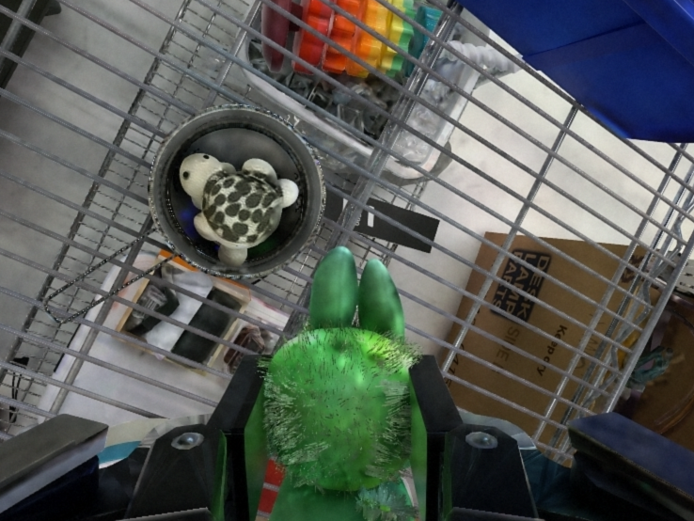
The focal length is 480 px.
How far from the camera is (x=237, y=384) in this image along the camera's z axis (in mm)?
103

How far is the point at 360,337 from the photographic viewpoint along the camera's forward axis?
11.1cm

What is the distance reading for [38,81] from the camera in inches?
34.44

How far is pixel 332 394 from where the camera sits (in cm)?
10.0

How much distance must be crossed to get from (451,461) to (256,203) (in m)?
0.225

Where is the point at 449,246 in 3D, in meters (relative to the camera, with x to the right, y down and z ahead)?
(0.242, -0.032, 1.135)

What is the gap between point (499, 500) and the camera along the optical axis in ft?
0.205

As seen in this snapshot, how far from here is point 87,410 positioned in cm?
68.9

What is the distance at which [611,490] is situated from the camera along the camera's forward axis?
66 mm

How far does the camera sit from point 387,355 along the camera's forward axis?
109mm

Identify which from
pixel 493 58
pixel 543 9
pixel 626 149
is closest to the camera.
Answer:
pixel 543 9

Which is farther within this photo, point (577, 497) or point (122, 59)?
point (122, 59)

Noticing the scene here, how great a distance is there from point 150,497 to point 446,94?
2.749ft

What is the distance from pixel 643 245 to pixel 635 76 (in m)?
0.161

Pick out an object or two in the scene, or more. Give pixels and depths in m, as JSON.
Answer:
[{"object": "green toy", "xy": [351, 485], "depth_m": 0.106}]

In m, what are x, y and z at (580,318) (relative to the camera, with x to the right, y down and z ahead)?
(0.401, 0.099, 0.826)

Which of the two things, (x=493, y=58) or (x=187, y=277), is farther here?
(x=493, y=58)

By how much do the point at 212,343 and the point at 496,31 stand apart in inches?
20.10
